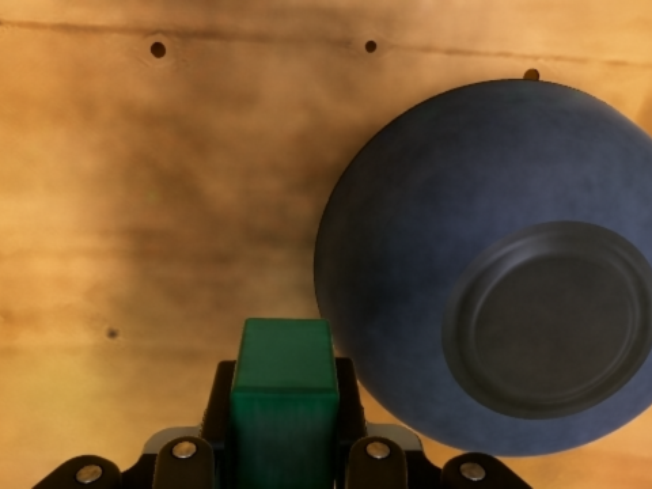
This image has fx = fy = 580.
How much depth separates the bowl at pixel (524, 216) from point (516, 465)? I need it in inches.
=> Just about 4.3 inches.
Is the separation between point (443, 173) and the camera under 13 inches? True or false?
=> true
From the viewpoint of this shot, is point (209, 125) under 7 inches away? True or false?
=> false
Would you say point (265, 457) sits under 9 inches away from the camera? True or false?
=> true
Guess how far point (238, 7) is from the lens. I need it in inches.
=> Looks like 9.3 inches.
